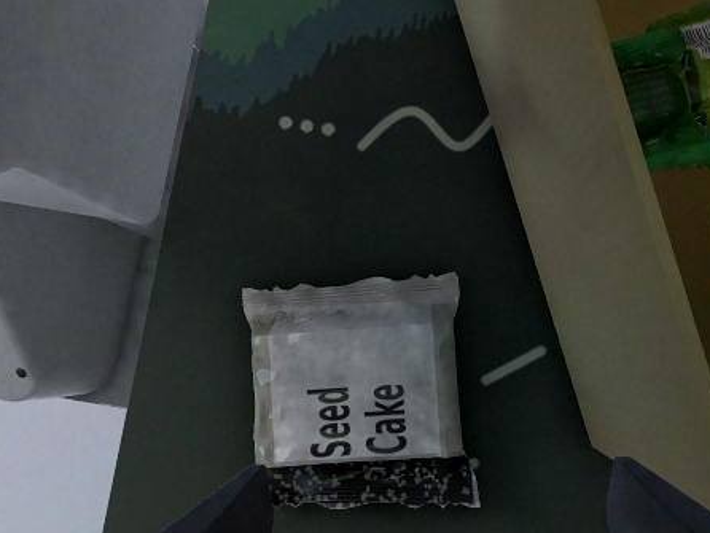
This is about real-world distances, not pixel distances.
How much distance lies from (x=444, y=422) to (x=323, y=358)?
45mm

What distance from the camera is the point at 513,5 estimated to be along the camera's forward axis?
15.8 cm

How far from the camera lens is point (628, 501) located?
92 millimetres

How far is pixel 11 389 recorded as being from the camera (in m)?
0.573

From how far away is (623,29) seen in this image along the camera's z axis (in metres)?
0.210

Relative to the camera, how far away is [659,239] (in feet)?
0.348

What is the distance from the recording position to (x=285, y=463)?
0.189 metres

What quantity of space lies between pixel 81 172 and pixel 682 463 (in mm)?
286

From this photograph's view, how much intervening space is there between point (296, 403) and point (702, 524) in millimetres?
136

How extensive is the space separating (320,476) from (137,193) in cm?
22.2

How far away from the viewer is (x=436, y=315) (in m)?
0.194

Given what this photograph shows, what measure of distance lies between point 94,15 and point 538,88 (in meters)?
0.228

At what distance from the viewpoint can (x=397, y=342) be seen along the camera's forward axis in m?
0.189

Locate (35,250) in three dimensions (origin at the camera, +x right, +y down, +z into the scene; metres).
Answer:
(-0.280, -0.011, 0.556)

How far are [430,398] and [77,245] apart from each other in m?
0.498

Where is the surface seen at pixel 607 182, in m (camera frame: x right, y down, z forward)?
(0.056, -0.018, 0.122)

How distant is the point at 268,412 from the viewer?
7.55 inches

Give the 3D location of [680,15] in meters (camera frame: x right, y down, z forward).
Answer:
(0.120, -0.092, 0.204)
